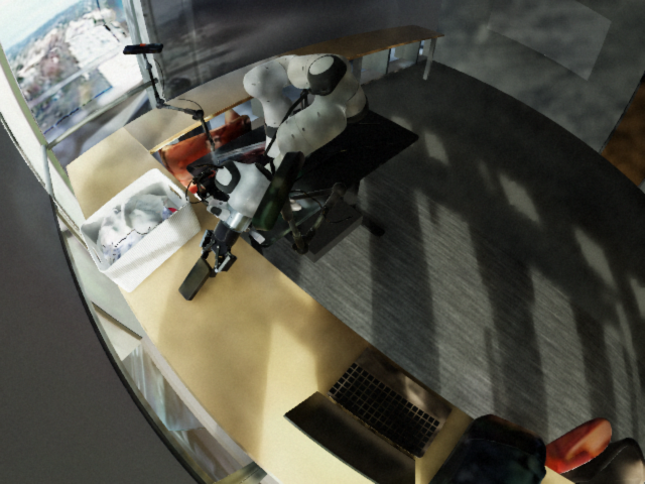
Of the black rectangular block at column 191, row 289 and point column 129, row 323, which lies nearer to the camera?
the black rectangular block at column 191, row 289
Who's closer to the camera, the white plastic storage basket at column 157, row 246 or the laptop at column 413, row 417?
the laptop
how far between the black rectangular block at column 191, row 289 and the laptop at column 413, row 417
approx. 732 mm
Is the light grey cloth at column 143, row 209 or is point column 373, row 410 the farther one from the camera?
the light grey cloth at column 143, row 209
